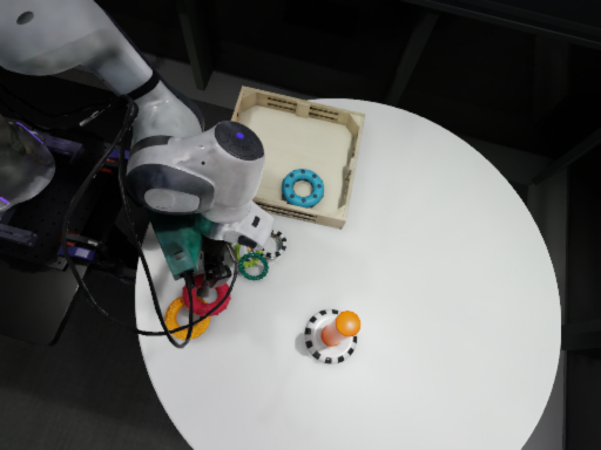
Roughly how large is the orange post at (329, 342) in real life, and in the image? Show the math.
Actual size ≈ 10.3 cm
Edges: (324, 363), (337, 310)
Size in the image = √((337 - 324)² + (363 - 310)²) = 55 px
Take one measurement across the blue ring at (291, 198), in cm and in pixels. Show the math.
Actual size ≈ 9.4 cm
Edges: (281, 188), (323, 188)
Size in the image = 323 - 281 = 42 px
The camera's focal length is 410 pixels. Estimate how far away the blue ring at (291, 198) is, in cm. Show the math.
Distance = focal length · actual size / size in the image = 410 · 9.4 / 42 = 91.8 cm
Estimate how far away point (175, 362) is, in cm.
78.0
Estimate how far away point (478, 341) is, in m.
0.848
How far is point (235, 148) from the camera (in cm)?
51.6
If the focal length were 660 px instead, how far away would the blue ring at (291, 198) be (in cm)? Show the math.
Distance = focal length · actual size / size in the image = 660 · 9.4 / 42 = 147.7 cm
